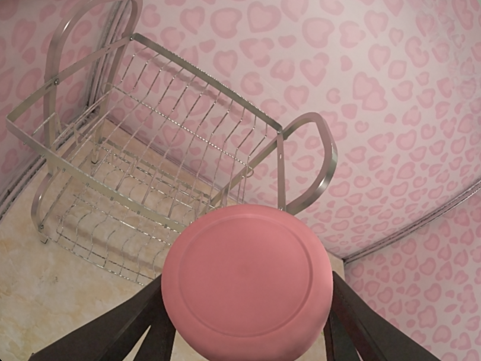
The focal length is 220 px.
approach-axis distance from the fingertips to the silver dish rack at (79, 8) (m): 0.089
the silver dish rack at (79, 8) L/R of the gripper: left
